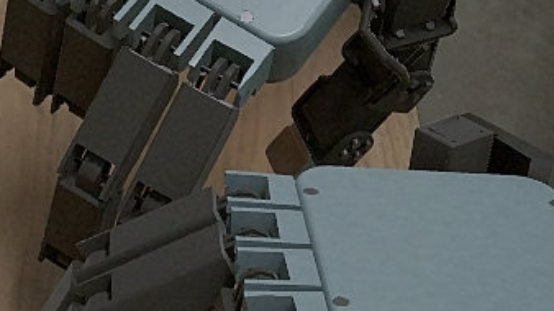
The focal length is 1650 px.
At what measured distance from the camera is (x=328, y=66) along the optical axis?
89.6 cm

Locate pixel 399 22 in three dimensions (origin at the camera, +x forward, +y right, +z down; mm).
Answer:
(609, 45, -49)

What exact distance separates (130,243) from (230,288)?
47mm

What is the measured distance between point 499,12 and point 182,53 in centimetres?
111.8

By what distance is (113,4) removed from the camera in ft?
1.91

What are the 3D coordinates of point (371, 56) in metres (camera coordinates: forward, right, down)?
(0.642, 0.037, -0.038)

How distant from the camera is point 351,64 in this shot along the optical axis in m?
0.65

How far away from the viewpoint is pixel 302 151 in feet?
2.18

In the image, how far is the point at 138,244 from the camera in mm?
533

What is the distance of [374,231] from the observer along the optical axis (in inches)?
20.33

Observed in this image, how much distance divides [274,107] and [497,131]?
27.9cm

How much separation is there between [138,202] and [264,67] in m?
0.07

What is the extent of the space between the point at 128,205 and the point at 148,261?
6.2 cm

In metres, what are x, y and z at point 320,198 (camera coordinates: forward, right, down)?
(0.532, 0.014, 0.014)

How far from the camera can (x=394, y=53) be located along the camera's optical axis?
0.62 m

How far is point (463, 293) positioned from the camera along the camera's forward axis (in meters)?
0.49

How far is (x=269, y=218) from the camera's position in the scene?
1.719 feet
